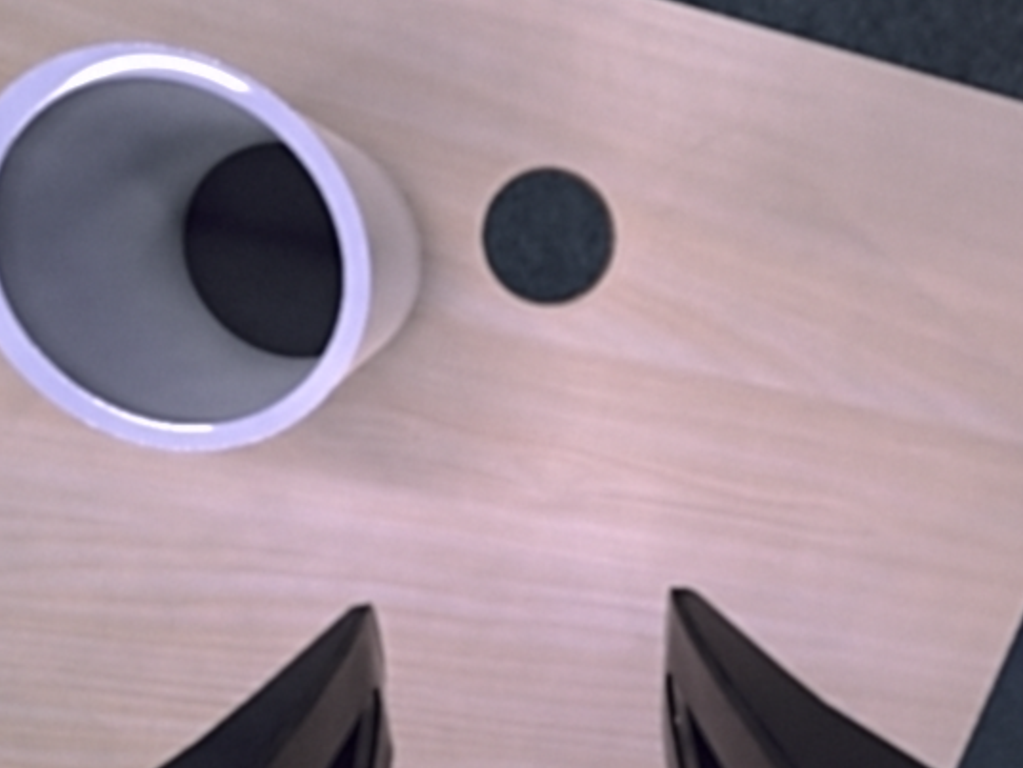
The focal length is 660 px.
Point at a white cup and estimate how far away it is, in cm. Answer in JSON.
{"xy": [138, 176], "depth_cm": 18.4}
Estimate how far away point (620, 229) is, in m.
0.241
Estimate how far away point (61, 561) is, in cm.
25.8
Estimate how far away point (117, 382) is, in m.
0.163
